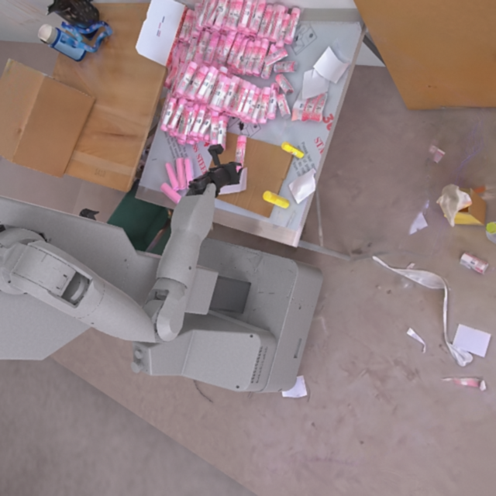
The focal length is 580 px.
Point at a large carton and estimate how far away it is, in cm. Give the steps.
Location: (40, 141)
Opposite edges: (17, 164), (52, 77)
Apparent size = sqrt((52 - 17)^2 + (164 - 77)^2) = 94 px
True size ≈ 37.3 cm
Distance = focal length * true size / apparent size = 580 * 37.3 / 94 = 230.1 cm
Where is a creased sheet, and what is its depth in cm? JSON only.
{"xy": [317, 83], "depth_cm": 189.0}
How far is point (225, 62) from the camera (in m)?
2.124
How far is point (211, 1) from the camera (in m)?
2.098
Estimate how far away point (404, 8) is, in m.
1.690
